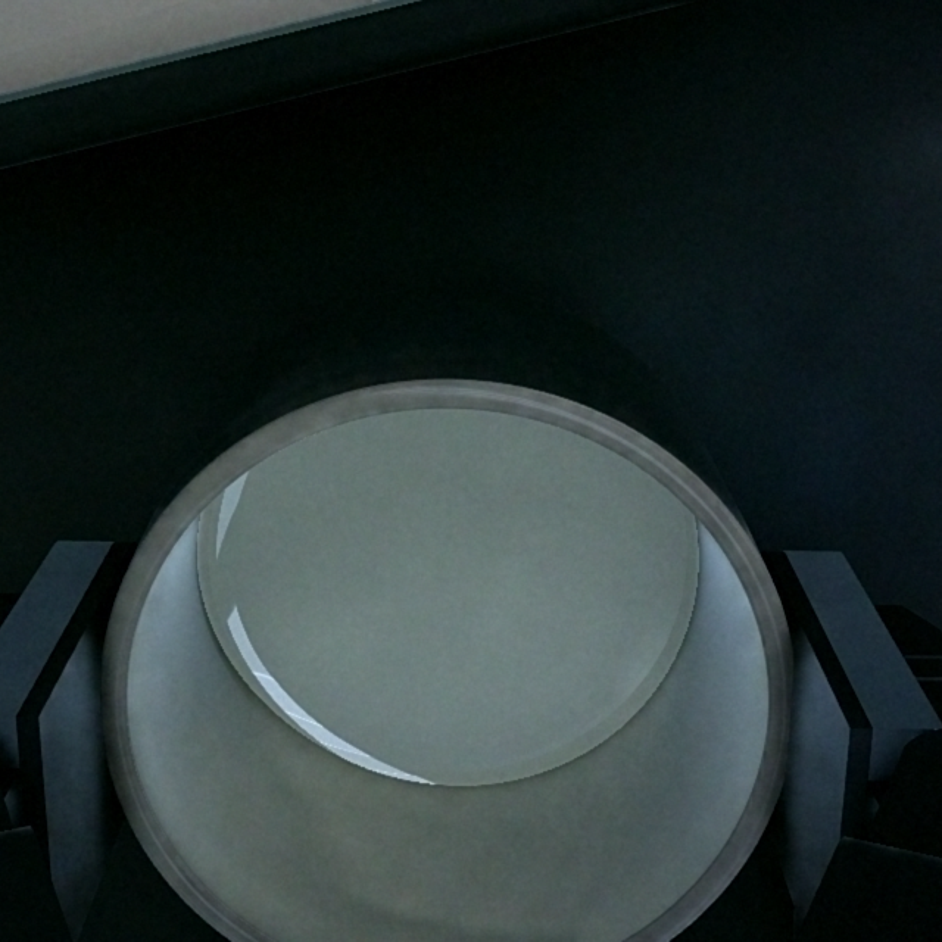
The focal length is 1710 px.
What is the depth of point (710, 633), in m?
0.163
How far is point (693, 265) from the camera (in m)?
0.193
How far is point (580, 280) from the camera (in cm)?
19.4
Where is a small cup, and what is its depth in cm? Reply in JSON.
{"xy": [296, 685], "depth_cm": 17.5}
